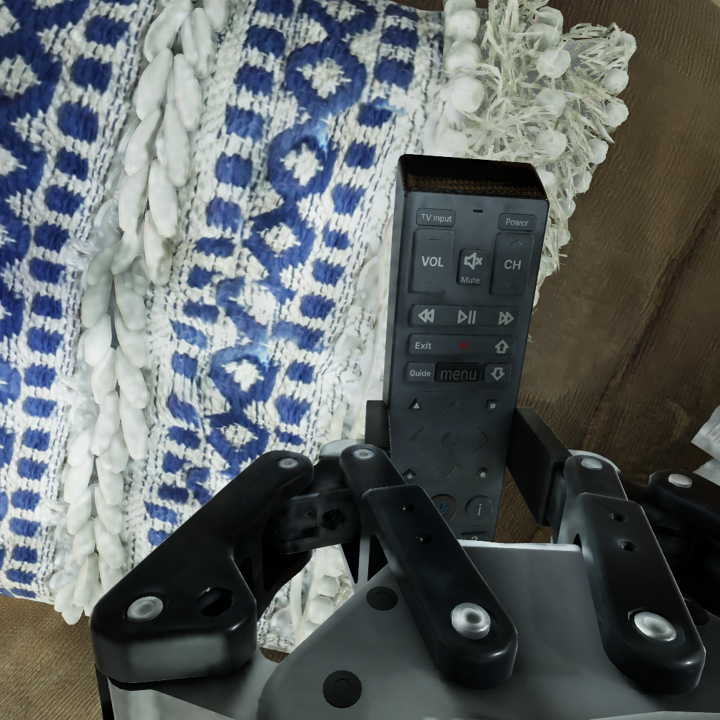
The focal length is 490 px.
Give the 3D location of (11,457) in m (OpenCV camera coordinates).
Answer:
(-0.193, 0.054, 0.268)

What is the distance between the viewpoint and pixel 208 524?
0.091m

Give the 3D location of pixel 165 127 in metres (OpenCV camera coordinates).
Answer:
(-0.090, -0.108, 0.226)

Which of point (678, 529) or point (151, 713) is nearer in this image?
point (151, 713)

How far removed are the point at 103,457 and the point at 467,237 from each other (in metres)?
0.227

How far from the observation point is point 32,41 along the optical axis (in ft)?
0.740

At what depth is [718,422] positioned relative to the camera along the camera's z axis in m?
0.340

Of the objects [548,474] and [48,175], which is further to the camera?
[48,175]

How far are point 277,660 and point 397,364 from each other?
328mm

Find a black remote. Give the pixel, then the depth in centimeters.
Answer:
(487,275), 14.7 centimeters

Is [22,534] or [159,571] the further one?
[22,534]

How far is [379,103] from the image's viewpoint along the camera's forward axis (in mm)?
239

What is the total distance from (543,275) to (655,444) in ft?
0.745

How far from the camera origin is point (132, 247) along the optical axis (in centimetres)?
23.9

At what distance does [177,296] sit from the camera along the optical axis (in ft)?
0.814

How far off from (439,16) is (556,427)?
1.016 feet

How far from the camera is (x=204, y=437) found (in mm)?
269

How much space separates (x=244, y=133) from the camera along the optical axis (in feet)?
0.761
